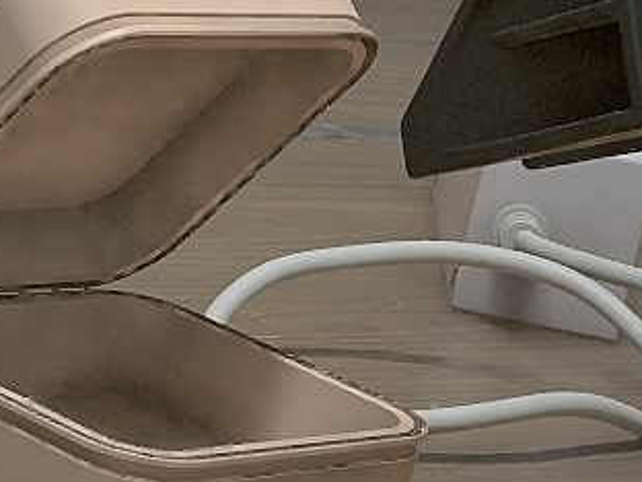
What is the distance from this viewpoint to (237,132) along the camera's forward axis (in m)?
0.912

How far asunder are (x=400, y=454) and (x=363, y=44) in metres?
0.088

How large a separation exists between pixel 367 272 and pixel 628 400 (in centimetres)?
10.2

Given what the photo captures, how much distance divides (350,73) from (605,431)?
0.524ft

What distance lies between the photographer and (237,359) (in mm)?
914

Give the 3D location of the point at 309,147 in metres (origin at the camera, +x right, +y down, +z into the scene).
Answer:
(-0.003, -0.029, 1.259)

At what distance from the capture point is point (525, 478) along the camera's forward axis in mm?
957

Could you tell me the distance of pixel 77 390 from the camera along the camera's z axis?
0.928m

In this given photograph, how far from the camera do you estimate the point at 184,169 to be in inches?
36.33

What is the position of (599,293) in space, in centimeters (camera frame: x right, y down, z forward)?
(6.9, 1.3, 102.2)

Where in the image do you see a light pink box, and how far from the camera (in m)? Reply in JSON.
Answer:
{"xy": [233, 466], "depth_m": 0.829}

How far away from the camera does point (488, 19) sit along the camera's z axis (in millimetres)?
826

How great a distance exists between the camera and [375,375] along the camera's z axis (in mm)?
1016

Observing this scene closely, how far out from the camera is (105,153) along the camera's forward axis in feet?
3.002

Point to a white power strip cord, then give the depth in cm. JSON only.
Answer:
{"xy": [560, 264], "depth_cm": 105.9}
